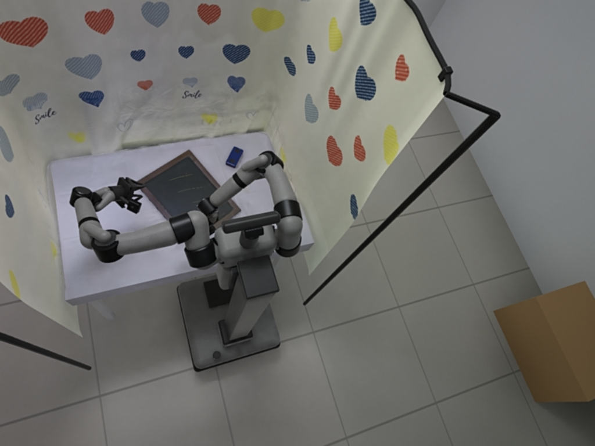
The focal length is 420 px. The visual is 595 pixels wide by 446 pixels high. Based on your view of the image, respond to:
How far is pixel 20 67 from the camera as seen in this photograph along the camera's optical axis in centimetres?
140.5

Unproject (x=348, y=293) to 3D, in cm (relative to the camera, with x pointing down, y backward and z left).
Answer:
(45.1, -269.6, -32.8)

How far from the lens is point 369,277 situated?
2770 millimetres

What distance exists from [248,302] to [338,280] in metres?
1.407

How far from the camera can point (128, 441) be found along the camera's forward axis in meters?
2.134

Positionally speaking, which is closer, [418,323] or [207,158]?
[207,158]

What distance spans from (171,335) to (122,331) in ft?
0.862

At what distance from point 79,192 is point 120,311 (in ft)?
3.780

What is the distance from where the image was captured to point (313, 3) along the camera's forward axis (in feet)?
4.587

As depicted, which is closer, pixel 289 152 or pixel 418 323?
pixel 289 152

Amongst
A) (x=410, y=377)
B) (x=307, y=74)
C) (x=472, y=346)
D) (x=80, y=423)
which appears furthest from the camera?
(x=472, y=346)

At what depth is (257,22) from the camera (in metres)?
1.558

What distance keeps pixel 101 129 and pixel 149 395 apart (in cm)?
138.3

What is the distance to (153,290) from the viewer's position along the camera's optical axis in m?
2.450

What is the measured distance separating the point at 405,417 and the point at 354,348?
18.85 inches

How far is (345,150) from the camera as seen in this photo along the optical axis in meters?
1.507

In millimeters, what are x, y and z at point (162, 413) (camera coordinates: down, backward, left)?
(998, -2215, 706)

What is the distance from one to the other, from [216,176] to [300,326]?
1085 mm

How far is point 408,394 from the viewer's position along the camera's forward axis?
2.523 metres

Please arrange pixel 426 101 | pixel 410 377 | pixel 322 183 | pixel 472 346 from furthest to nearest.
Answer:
pixel 472 346 → pixel 410 377 → pixel 322 183 → pixel 426 101

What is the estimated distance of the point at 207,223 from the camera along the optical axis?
1.343 metres

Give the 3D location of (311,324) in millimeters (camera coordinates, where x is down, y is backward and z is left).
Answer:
(620, -2565, -83)

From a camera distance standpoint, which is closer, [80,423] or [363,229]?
[80,423]
